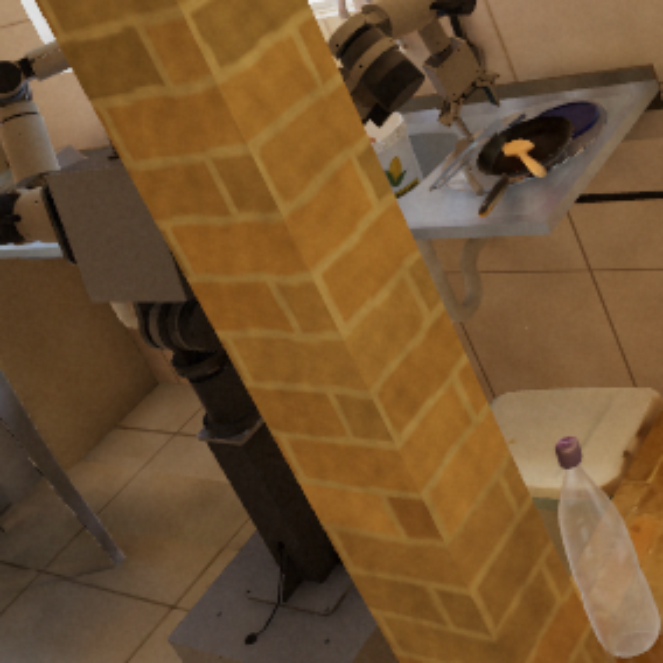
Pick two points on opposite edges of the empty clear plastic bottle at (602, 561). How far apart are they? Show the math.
True size ≈ 9.0 cm
Edge pixels: (572, 573), (634, 549)
Size in pixels = √((634 - 572)² + (573 - 549)²) = 66 px
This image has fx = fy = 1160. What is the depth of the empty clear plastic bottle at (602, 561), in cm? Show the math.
Distance from the camera = focal length × true size / size in pixels = 1160 × 9.0 / 66 = 158.2 cm
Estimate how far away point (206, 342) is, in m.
2.20
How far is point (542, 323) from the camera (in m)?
2.98
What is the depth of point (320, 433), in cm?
128.5
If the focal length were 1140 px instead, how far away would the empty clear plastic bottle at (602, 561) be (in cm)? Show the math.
Distance from the camera = focal length × true size / size in pixels = 1140 × 9.0 / 66 = 155.5 cm
